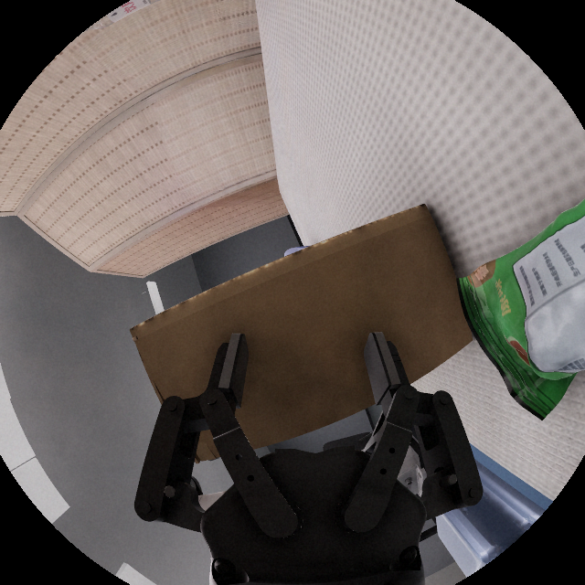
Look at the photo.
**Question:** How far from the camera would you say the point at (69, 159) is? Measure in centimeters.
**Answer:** Roughly 38.8 centimeters from the viewpoint.

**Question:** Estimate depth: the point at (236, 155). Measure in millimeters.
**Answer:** Roughly 694 millimeters from the viewpoint.

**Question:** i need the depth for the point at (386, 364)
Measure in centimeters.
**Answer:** The point at (386, 364) sits about 10.5 centimeters away.

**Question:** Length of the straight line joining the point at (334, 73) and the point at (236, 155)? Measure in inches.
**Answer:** Just about 25.0 inches.

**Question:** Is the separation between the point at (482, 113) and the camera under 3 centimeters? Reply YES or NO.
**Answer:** NO

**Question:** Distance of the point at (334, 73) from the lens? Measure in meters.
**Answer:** Somewhere near 0.162 meters.

